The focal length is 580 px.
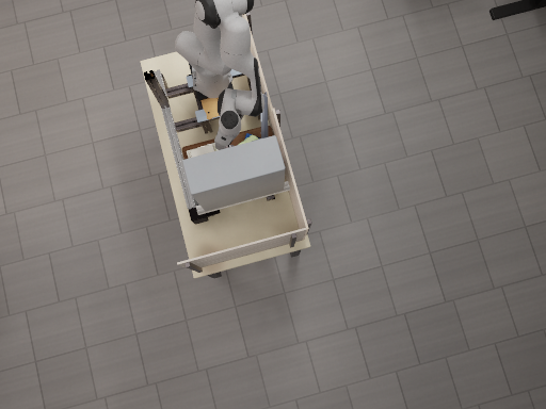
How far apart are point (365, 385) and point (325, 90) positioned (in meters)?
1.825

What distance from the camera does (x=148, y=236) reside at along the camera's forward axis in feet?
11.667

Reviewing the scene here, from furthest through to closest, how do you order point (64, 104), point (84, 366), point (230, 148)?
point (64, 104) > point (84, 366) > point (230, 148)

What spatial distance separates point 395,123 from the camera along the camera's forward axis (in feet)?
12.035

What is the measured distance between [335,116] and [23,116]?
197.4 cm

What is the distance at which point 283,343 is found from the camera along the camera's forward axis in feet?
11.299

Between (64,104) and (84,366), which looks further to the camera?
(64,104)

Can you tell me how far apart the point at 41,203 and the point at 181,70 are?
1344 mm

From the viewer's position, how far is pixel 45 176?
3.624m

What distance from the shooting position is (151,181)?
361.4 cm

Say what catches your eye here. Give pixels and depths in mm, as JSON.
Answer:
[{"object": "washing machine", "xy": [259, 161], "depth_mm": 2248}]

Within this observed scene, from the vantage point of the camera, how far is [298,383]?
3.404 meters

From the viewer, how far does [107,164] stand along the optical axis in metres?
3.635

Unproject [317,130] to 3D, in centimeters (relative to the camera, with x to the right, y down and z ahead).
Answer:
(27.9, -46.7, 366.3)

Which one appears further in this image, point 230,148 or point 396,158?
point 396,158

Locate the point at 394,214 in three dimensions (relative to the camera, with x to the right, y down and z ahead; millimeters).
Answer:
(743, 62, 3570)

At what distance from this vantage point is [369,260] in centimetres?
352.3

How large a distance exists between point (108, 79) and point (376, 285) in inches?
84.03
